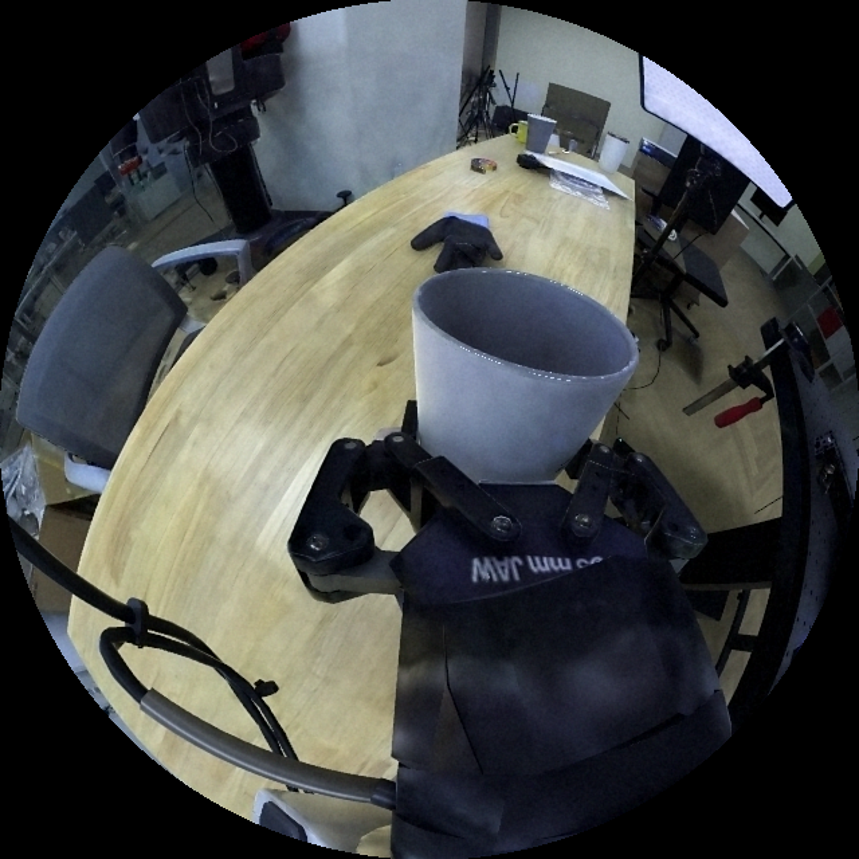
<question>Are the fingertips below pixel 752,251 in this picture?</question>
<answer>Yes</answer>
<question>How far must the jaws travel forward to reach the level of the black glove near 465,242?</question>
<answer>About 283 millimeters</answer>
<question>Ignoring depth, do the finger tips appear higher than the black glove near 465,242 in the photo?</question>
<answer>No</answer>
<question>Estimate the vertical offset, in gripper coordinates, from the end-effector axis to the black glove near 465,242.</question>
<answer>Up by 124 millimeters</answer>
